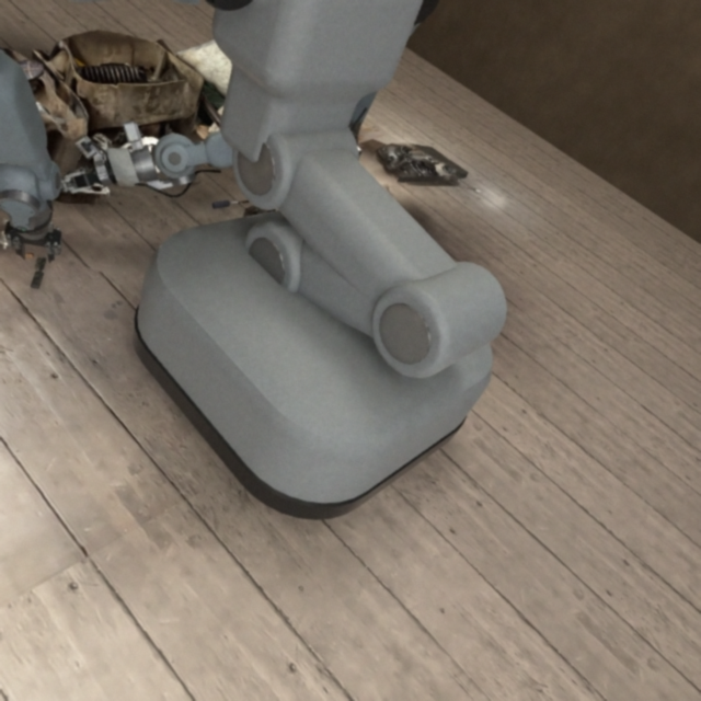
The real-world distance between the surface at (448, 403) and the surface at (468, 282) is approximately 23.4 centimetres.
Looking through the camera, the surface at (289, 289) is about 111.6 centimetres away.
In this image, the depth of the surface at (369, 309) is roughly 101.1 centimetres.
